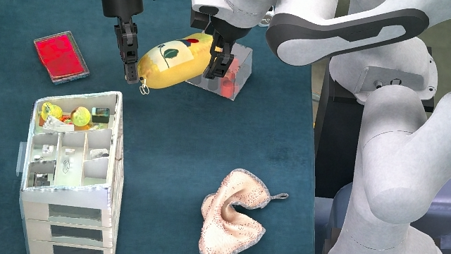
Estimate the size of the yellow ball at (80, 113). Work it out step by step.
True size ≈ 3.4 cm
Edges: (80, 106), (80, 126)
Size in pixels = 126 − 106 = 20 px
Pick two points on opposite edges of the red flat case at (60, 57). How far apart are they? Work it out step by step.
True size ≈ 8.3 cm
Edges: (43, 65), (79, 50)
Size in pixels = √((79 − 43)² + (65 − 50)²) = 39 px
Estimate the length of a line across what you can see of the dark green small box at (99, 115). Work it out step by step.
True size ≈ 3.2 cm
Edges: (91, 115), (109, 115)
Size in pixels = 109 − 91 = 18 px
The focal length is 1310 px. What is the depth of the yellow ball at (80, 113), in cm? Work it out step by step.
Depth = focal length × true size / size in pixels = 1310 × 3.4 / 20 = 222.7 cm
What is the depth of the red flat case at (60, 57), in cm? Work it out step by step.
Depth = focal length × true size / size in pixels = 1310 × 8.3 / 39 = 278.8 cm
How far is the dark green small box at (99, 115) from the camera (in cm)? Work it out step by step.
Depth = focal length × true size / size in pixels = 1310 × 3.2 / 18 = 232.9 cm
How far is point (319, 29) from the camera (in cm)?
203.1
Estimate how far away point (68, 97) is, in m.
2.309
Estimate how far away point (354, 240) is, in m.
2.249
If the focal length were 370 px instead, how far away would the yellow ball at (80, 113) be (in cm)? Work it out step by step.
Depth = focal length × true size / size in pixels = 370 × 3.4 / 20 = 62.9 cm
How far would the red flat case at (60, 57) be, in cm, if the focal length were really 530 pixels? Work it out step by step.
Depth = focal length × true size / size in pixels = 530 × 8.3 / 39 = 112.8 cm
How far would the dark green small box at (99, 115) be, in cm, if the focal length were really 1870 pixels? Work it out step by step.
Depth = focal length × true size / size in pixels = 1870 × 3.2 / 18 = 332.4 cm
